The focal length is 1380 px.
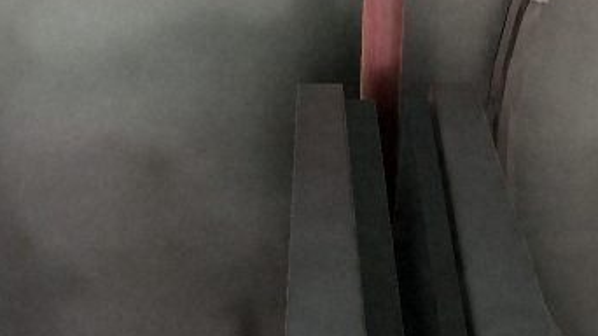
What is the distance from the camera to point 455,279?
11.1 cm

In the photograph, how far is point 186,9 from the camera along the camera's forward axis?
142 mm

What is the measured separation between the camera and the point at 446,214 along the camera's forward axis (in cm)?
11.7

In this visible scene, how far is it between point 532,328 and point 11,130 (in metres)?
0.064

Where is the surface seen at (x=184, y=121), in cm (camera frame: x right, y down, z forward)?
(-1.2, -0.5, 14.7)

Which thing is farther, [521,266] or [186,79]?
[186,79]

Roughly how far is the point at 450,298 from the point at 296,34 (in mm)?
43

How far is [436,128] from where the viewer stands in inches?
4.97

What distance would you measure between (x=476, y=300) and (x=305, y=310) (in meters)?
0.014

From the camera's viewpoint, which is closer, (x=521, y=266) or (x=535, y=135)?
(x=521, y=266)

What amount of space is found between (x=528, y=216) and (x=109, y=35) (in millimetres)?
50

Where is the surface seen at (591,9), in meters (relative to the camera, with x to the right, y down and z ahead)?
(0.030, -0.016, 0.144)

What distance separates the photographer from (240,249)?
15.3 centimetres

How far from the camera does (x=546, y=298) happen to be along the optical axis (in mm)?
157

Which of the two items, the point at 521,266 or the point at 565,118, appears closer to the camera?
the point at 521,266

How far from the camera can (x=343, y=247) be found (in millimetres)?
113

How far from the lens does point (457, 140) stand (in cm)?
12.3

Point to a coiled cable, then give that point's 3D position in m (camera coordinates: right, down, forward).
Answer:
(509, 69), at (0.022, -0.010, 0.142)

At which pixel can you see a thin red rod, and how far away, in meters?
(375, 39), 0.132 meters
